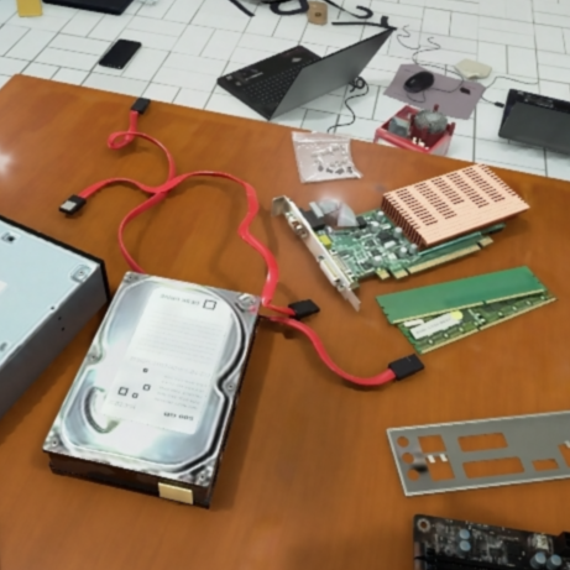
Operator: please estimate depth for the red sata cable located at (398, 367)
Robot: roughly 46.7 centimetres
Operator: Checking: how far is the green ram stick located at (495, 314) from my camera right now?
Robot: roughly 51.4 centimetres
Operator: what depth is the silver hard disk drive located at (170, 425) at
Robot: roughly 39.3 centimetres
Operator: Camera-wise, point (80, 111) or the graphics card located at (409, 230), which is closer?
Robot: the graphics card located at (409, 230)
Operator: For this image, determine the depth of point (124, 144).
Robot: roughly 61.1 centimetres
Operator: depth from camera for point (168, 98)
Robot: roughly 200.4 centimetres
Operator: Report the point-to-point distance between the silver hard disk drive located at (170, 425) and the green ram stick located at (495, 314).
Robot: roughly 26.7 centimetres
Operator: What distance separates the red sata cable located at (398, 367) from the graphics card located at (409, 230)?
Robot: roughly 13.0 centimetres
